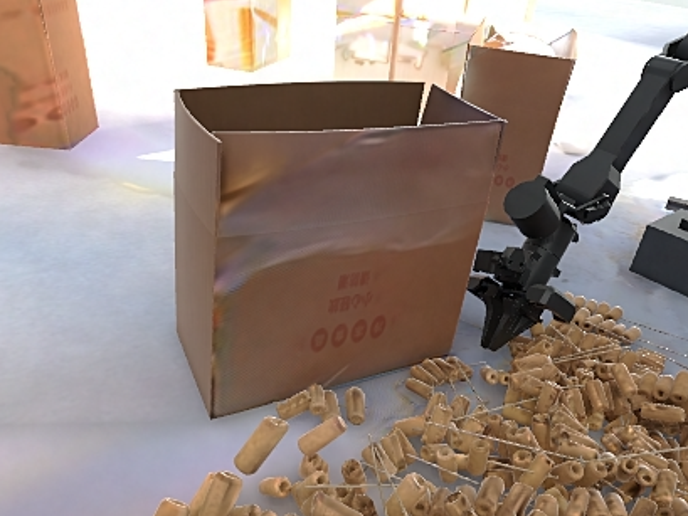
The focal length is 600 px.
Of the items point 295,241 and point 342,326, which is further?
point 342,326

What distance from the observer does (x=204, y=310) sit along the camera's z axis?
67.9 cm

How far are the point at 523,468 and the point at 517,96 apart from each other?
2.596 ft

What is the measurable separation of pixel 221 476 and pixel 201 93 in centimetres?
45.3

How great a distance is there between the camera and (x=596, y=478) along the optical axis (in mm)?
571

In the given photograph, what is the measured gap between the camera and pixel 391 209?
68.2 cm

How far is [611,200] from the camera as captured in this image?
2.716ft

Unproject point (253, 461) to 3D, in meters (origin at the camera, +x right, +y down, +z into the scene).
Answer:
(-0.078, 0.174, 0.491)

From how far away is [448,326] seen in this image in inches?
32.79

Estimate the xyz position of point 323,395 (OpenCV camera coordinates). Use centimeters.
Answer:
(-2.5, 17.2, 72.3)

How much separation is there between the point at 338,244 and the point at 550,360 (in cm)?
35.1

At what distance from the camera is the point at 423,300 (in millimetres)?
783

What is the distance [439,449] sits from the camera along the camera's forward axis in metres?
0.642

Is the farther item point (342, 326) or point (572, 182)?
point (572, 182)

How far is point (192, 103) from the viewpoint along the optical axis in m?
0.743

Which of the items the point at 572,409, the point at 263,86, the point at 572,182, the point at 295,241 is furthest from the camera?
the point at 572,182

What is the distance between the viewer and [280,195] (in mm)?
623

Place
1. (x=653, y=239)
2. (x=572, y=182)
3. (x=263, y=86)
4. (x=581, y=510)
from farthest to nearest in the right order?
1. (x=653, y=239)
2. (x=572, y=182)
3. (x=263, y=86)
4. (x=581, y=510)

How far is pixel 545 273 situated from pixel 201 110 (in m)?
0.496

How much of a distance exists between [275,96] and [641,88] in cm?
48.5

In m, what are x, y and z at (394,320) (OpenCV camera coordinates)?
(0.066, 0.083, 0.777)

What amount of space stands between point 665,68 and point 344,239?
1.621 ft
